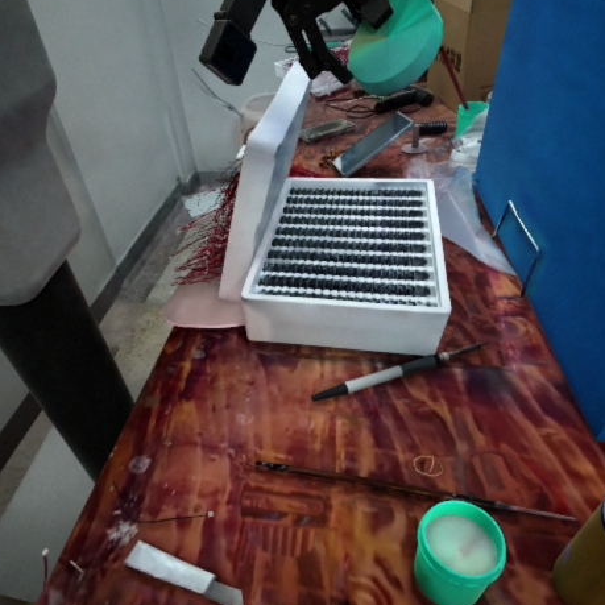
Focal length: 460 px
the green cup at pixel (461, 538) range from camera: 0.364 m.
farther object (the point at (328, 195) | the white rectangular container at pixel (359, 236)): The point at (328, 195).
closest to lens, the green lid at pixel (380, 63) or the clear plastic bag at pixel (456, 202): The green lid.
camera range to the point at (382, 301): 0.578 m.
